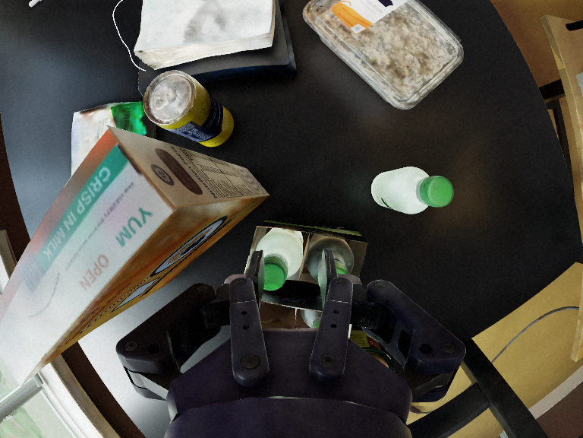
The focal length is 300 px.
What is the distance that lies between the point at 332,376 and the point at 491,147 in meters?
0.43

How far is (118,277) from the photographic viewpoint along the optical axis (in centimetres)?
11.7

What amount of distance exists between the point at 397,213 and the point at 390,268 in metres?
0.08

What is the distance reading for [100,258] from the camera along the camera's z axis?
10.9 centimetres

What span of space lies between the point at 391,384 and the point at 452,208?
1.183 ft

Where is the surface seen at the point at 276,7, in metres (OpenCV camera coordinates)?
(-0.020, -0.283, 0.333)

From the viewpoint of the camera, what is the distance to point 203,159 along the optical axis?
0.678 feet

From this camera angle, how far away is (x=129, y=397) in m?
0.45

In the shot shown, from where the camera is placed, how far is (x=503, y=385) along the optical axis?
30.3cm

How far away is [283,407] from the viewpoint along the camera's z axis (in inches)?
2.10

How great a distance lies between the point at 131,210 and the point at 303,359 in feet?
0.28

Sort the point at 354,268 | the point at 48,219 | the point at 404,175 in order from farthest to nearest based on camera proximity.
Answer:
1. the point at 354,268
2. the point at 404,175
3. the point at 48,219

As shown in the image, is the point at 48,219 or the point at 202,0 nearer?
the point at 48,219

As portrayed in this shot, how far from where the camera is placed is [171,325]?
0.11 m

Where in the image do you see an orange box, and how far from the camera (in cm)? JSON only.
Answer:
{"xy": [187, 195], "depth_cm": 12.4}

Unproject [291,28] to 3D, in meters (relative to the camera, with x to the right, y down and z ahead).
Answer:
(-0.001, -0.270, 0.365)

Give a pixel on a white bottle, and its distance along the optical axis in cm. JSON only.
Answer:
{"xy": [396, 189], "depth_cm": 27.8}

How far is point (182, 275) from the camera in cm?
41.1

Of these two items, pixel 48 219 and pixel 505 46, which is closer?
pixel 48 219
